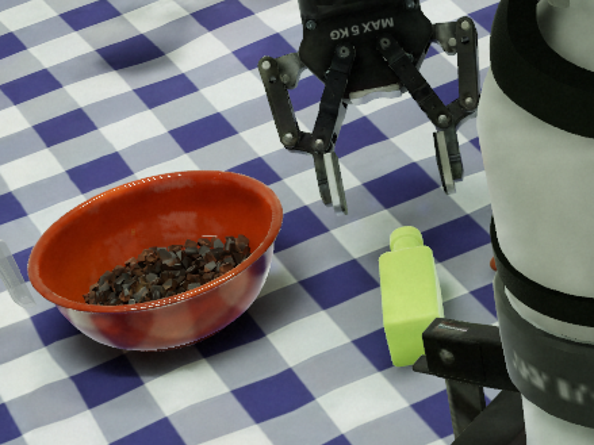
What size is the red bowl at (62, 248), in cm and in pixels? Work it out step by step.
Actual size ~ 15.1 cm
Opposite edges: (39, 293), (278, 233)
Size in the image = sqrt((278 - 39)**2 + (293 - 233)**2) = 246 px
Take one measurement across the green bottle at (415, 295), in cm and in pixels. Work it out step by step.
Actual size ~ 3.6 cm
Opposite edges: (381, 298), (440, 293)
Size in the image = sqrt((440 - 381)**2 + (298 - 293)**2) = 59 px
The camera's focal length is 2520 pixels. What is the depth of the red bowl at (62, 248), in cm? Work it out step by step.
Depth = focal length * actual size / size in the image = 2520 * 15.1 / 246 = 154.7 cm
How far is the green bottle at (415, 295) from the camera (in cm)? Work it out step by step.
Depth = focal length * actual size / size in the image = 2520 * 3.6 / 59 = 153.8 cm
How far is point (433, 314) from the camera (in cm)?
147.9
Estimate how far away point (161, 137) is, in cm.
181.6
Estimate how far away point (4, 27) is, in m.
2.037
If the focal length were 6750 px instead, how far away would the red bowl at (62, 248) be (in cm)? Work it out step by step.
Depth = focal length * actual size / size in the image = 6750 * 15.1 / 246 = 414.3 cm
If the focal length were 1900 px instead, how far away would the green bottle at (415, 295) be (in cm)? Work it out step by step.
Depth = focal length * actual size / size in the image = 1900 * 3.6 / 59 = 115.9 cm
